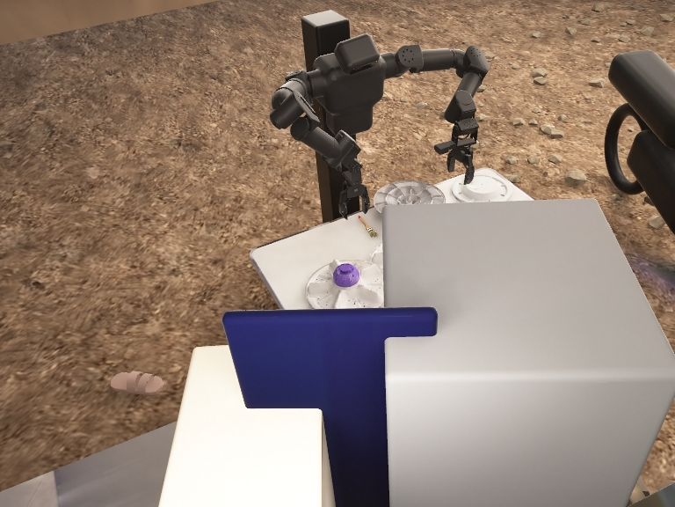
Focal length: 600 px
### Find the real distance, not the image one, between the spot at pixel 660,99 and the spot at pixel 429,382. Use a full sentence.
The Euclidean distance from the spot at pixel 660,99 to the spot at pixel 429,382 measures 2.80 metres.

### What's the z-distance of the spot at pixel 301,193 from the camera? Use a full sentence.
The z-distance from the camera to the spot at pixel 301,193 is 4.07 metres.

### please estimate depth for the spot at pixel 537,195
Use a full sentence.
The spot at pixel 537,195 has a depth from the camera of 3.85 metres.

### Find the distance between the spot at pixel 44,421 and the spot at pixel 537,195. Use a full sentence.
The 3D distance between the spot at pixel 44,421 and the spot at pixel 537,195 comes to 3.04 metres.

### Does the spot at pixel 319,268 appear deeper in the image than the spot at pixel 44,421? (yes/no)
no

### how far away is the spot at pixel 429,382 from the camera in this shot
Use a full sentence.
By my estimate, the spot at pixel 429,382 is 0.98 metres from the camera.

